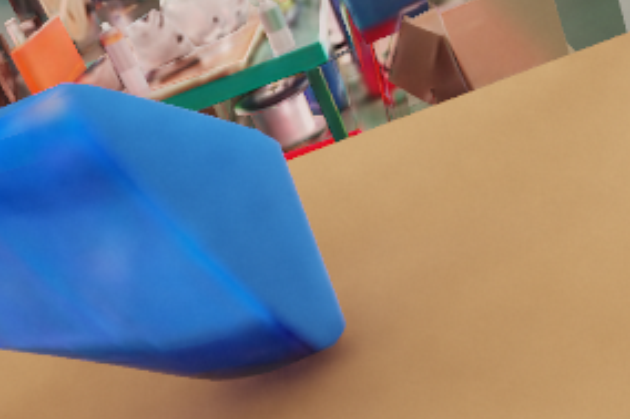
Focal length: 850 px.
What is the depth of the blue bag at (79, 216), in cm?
27.5
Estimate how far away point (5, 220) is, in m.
0.248
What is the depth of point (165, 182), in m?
0.250
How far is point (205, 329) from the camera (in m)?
0.265
